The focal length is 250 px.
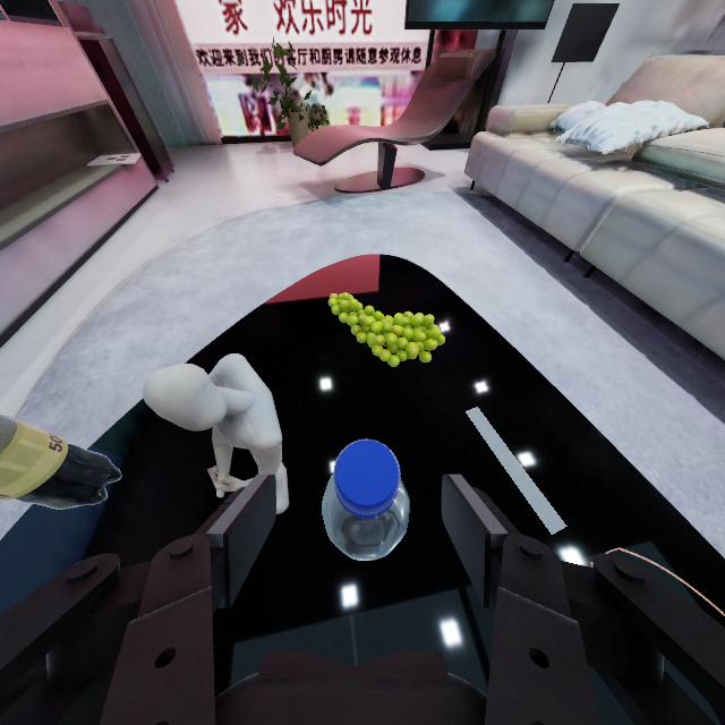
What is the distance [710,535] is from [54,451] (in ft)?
4.070

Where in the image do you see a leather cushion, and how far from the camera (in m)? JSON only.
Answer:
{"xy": [698, 155], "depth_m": 1.062}

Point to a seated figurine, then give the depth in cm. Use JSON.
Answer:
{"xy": [204, 395], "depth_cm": 17.4}

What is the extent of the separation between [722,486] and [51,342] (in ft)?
7.522

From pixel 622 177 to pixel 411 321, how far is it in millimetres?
1547

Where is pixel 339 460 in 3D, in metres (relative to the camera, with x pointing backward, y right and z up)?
(-0.111, -0.010, -0.044)

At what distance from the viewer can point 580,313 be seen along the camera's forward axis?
109.4 centimetres

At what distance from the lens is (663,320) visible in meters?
1.063

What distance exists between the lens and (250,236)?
1.571m

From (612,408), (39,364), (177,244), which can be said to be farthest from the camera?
(177,244)

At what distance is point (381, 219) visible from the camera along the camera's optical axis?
1.719 m

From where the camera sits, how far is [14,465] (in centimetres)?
22.2

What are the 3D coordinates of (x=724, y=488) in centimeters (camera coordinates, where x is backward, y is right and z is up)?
(-65.4, 95.9, -33.5)

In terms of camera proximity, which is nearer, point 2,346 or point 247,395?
point 247,395

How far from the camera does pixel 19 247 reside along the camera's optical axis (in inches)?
43.32

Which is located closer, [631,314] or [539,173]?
[631,314]

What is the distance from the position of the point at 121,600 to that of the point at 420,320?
447 mm

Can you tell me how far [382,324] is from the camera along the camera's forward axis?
0.458 metres

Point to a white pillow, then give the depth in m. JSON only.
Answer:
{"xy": [615, 145], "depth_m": 1.207}

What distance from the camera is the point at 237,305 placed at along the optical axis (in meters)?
1.142
